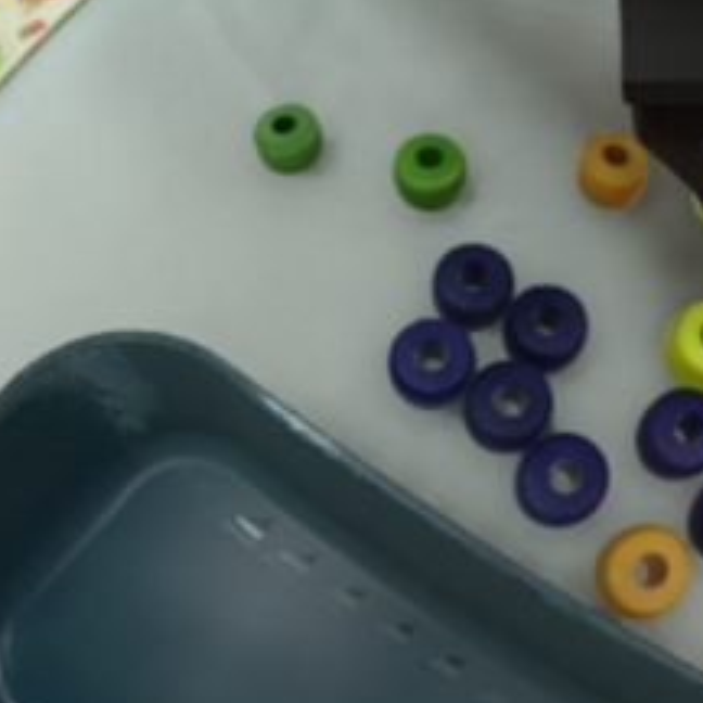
closest to lens, the spot at pixel (x=665, y=11) or the purple bead at (x=441, y=392):
spot at pixel (x=665, y=11)
closest to lens, the spot at pixel (x=506, y=652) or the spot at pixel (x=493, y=275):
spot at pixel (x=506, y=652)
closest to lens, the spot at pixel (x=144, y=662) or the spot at pixel (x=551, y=603):
spot at pixel (x=551, y=603)
